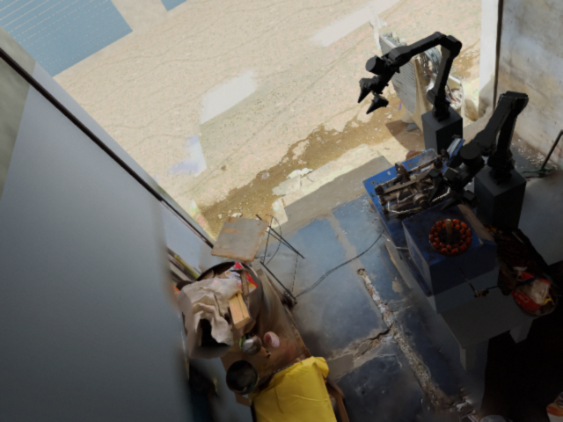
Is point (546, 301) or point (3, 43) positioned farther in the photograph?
point (3, 43)

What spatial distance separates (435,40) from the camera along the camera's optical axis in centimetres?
161.7

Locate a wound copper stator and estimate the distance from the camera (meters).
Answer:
[460,236], 1.280 meters

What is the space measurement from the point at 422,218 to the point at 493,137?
346mm

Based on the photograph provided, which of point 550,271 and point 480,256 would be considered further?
point 550,271

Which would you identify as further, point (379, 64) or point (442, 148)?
point (442, 148)

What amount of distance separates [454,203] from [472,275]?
33.1cm

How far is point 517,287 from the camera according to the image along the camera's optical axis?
5.128 ft

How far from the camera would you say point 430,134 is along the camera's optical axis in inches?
79.47

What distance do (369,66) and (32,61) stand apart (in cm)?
153.0

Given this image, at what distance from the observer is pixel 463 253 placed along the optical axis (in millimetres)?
1267

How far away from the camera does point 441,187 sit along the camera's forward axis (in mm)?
1347

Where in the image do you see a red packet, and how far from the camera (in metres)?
(526, 303), 1.518 metres

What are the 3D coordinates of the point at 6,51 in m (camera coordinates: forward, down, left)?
(1.673, -0.674, 1.161)

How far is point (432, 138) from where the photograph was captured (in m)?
2.02

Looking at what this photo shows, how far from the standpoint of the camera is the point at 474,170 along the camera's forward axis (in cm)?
128.8

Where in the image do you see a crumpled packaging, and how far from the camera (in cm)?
(544, 300), 152.4 cm

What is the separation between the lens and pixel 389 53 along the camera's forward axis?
164.6 cm

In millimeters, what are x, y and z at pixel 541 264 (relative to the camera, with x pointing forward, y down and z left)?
(1646, 221, -1080)

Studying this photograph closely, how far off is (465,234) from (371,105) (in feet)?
2.35
